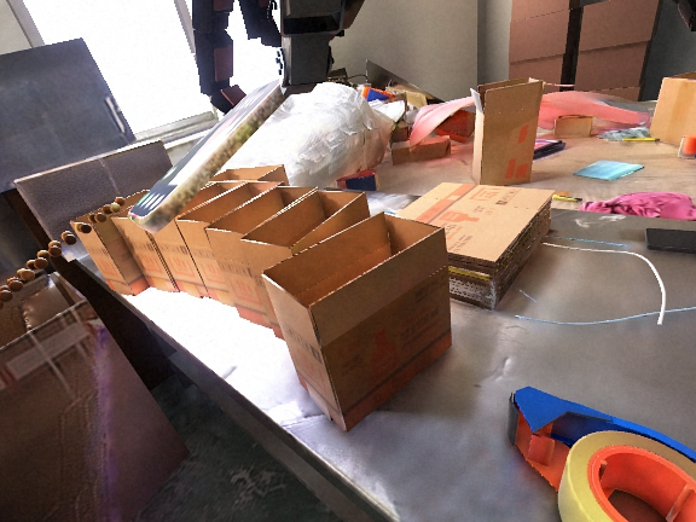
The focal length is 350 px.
Measured from the camera, the tall open carton at x=504, y=151 is 109 centimeters away.
distance from the surface at x=689, y=251 to the surface at x=73, y=377 is roughly 145 centimeters
The camera depth at the open brown box at x=358, y=319 is 39 centimeters.
The range from the camera to the surface at x=353, y=242 is 50 centimeters.
The distance from the camera to the tape dispenser at x=616, y=447 comes out to 32 centimeters.
From the viewpoint of this photo, the surface at x=689, y=369 is 44 centimeters away.
The distance from the camera to the surface at x=17, y=377 comes out to 84 centimeters.
The distance from the camera to the surface at x=689, y=251 comes out to 63 centimeters.
